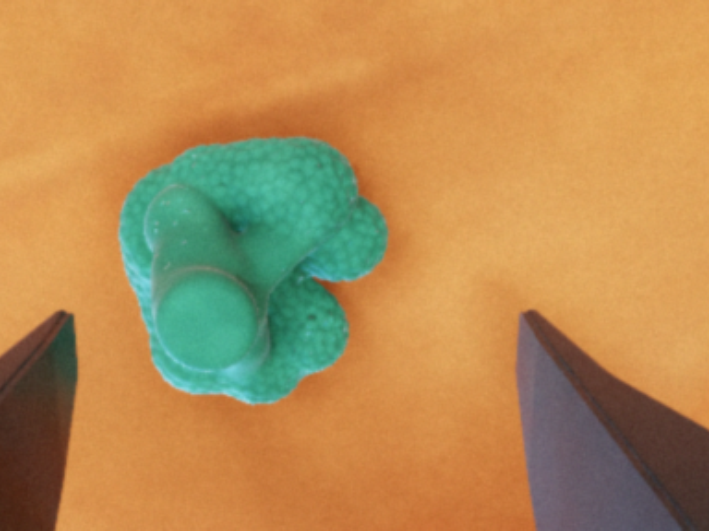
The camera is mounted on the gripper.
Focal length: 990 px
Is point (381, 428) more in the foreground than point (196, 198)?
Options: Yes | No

No

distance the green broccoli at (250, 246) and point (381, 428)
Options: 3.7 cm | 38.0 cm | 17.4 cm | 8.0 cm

8.0 cm

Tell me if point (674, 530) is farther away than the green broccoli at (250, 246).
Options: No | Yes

No

